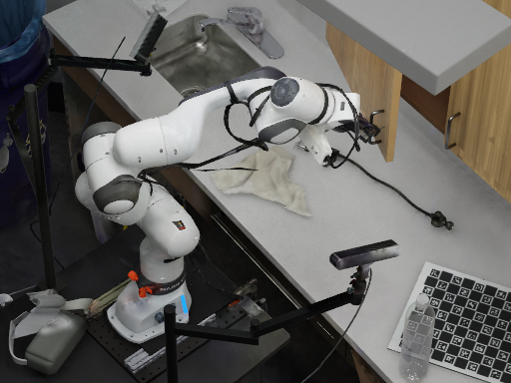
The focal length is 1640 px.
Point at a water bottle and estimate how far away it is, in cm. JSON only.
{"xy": [412, 363], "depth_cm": 400.6}
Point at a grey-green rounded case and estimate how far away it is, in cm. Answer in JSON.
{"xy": [50, 356], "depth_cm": 409.8}
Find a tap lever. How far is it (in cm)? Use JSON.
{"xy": [252, 14], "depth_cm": 483.9}
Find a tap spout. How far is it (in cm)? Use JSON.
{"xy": [215, 21], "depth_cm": 477.2}
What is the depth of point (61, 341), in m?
4.129
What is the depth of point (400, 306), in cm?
423.4
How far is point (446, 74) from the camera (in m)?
2.685
